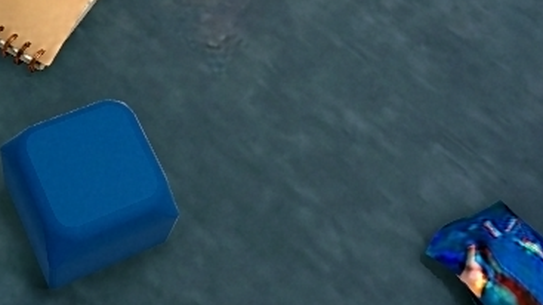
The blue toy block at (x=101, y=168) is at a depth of 325 millimetres.
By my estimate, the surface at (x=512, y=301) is 388 millimetres from the camera.
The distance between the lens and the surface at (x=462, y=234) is 410 millimetres.
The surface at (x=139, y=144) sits 334 millimetres from the camera.
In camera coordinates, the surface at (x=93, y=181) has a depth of 322 millimetres.
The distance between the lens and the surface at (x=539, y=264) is 400 millimetres.
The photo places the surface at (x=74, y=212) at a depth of 315 millimetres.
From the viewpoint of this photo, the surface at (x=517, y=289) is 389 millimetres away.
